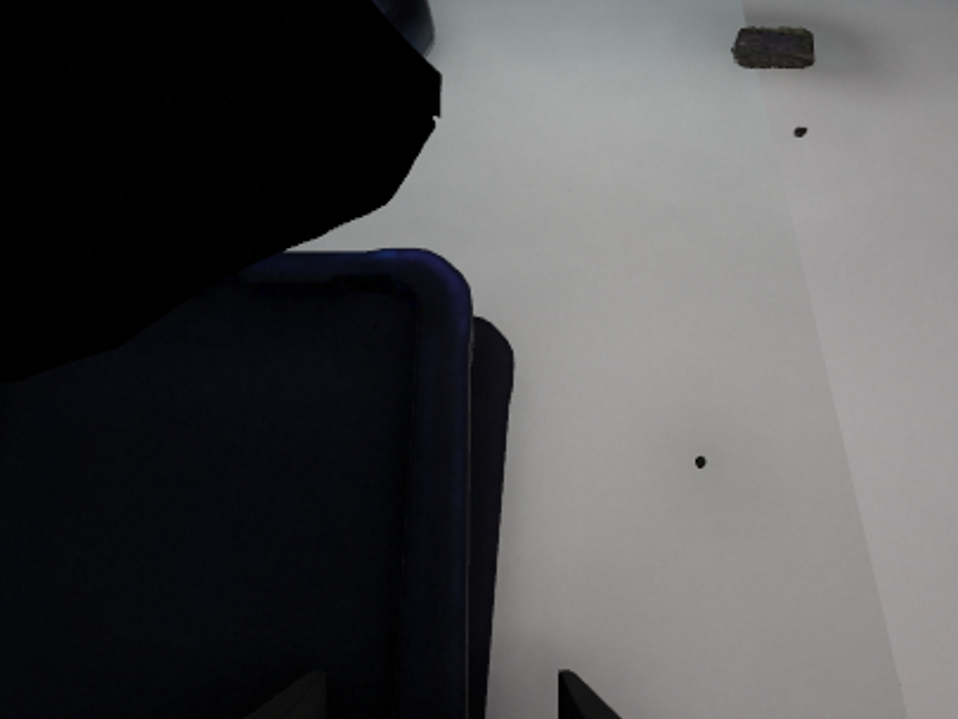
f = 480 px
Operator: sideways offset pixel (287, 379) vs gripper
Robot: Left: 1.9 inches.
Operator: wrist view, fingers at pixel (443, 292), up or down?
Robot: Up.
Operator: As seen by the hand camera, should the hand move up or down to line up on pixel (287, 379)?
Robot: Up.
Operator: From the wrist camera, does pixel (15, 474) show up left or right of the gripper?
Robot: Left.
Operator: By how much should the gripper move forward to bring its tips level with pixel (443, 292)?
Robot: Approx. 1.4 inches.
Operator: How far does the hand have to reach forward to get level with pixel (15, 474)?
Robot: Approx. 1.2 inches.
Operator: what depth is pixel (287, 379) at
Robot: Approx. 5.4 inches.
